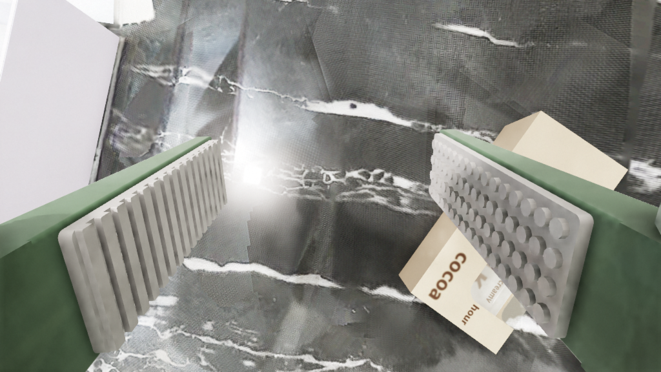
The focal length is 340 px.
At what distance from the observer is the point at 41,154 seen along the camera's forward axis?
161 millimetres

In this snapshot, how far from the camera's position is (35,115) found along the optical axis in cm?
15.4

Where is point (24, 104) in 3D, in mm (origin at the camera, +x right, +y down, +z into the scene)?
(-133, -36, 148)

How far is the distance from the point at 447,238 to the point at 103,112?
0.199 meters

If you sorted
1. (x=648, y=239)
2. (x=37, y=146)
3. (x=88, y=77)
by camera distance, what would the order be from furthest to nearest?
(x=88, y=77) > (x=37, y=146) > (x=648, y=239)

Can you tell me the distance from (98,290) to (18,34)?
0.151 meters

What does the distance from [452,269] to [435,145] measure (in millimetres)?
70

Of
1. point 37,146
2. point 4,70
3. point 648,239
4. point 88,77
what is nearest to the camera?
point 648,239

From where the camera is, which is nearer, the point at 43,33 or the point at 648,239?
the point at 648,239

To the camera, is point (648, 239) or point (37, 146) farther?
point (37, 146)

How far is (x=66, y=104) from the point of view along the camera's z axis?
6.66 inches

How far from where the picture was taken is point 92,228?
0.164 ft

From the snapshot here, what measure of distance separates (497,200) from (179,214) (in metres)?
0.071

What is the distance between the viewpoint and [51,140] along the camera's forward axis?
16.5cm

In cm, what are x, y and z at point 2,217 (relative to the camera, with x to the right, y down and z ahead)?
(-14.3, 1.4, 14.8)

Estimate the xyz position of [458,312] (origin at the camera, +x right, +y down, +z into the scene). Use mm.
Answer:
(57, 57, 152)

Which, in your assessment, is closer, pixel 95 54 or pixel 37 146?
pixel 37 146

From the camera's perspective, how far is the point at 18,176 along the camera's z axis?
152 mm

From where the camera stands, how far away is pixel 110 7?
19.1cm

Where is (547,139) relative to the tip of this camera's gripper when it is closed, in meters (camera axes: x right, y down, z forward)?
(0.098, -0.013, 0.032)

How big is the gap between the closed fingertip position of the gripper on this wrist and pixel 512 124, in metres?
0.113

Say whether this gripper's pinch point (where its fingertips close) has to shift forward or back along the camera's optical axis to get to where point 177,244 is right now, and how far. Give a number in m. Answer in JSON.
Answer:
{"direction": "back", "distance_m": 0.042}

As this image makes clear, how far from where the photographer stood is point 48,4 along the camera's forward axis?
0.493ft

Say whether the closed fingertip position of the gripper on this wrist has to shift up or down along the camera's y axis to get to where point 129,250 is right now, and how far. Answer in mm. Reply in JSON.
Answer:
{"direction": "down", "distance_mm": 19}

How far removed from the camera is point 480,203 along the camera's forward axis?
0.076m
